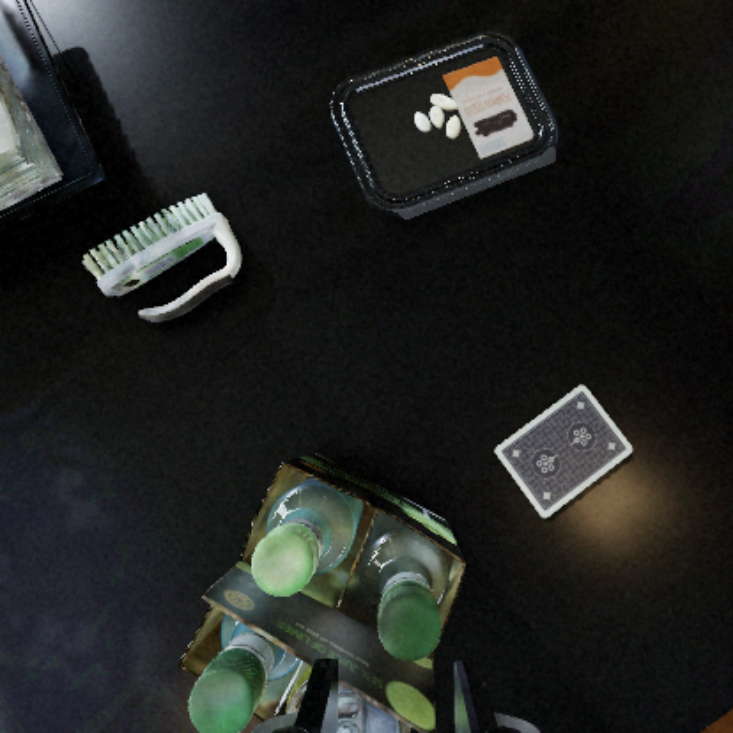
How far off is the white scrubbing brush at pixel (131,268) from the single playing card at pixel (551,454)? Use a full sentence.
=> In the real scene, the single playing card at pixel (551,454) and the white scrubbing brush at pixel (131,268) are separated by 13.4 inches, point to point.
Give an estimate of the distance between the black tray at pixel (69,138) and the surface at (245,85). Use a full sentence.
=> The 3D distance between the black tray at pixel (69,138) and the surface at (245,85) comes to 5.7 inches.
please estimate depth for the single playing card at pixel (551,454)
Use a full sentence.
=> The image puts the single playing card at pixel (551,454) at a depth of 13.9 inches.
